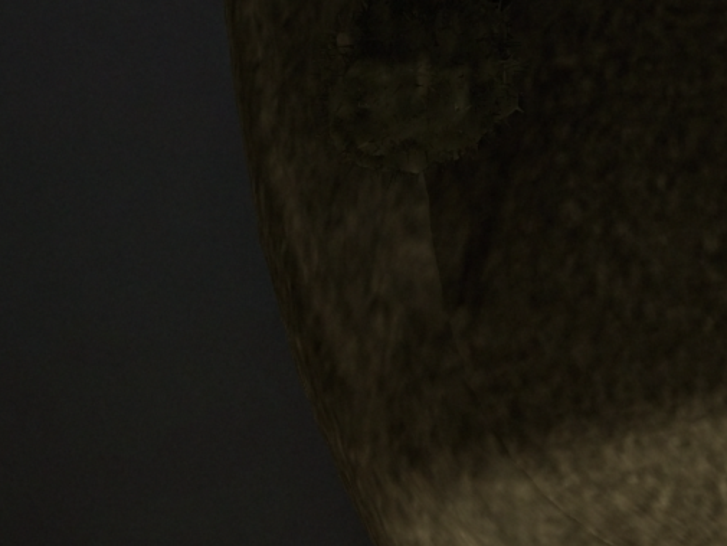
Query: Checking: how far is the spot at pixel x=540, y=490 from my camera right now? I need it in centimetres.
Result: Approx. 47.1cm.
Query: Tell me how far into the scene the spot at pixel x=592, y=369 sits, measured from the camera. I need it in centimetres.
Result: Approx. 47.2cm.
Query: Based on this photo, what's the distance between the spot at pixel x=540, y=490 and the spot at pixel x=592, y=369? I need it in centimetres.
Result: Approx. 1.3cm.
